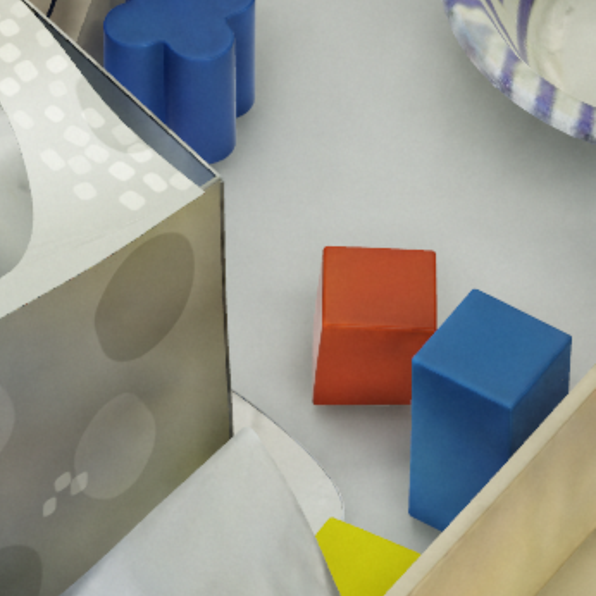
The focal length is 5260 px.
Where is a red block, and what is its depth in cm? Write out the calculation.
Position in the image: (357, 347)
Edges: (374, 248), (374, 404)
Apparent span = 404 - 248 = 156 px
True span: about 4.1 cm
Depth = focal length * true span / apparent span = 5260 * 4.1 / 156 = 138.2 cm
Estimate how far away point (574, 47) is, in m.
1.457
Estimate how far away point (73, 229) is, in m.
1.176
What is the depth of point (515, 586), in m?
1.309
